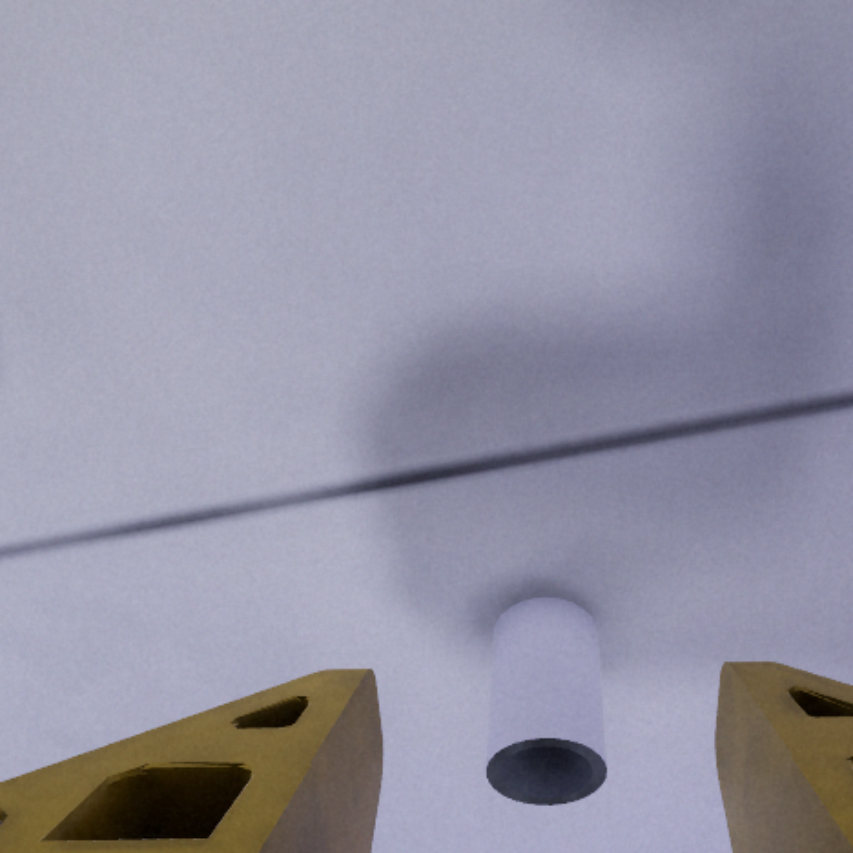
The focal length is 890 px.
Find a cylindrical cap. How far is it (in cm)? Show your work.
Position in the image: (554, 695)
Opposite edges: (490, 701), (603, 701)
Size in the image = 603 − 490 = 113 px
Physical size ≈ 1.6 cm
Distance from the camera = focal length × physical size ÷ size in the image = 890 × 1.6 ÷ 113 = 12.6 cm
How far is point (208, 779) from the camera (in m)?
0.070
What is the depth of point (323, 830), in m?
0.073
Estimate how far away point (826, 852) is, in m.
0.062
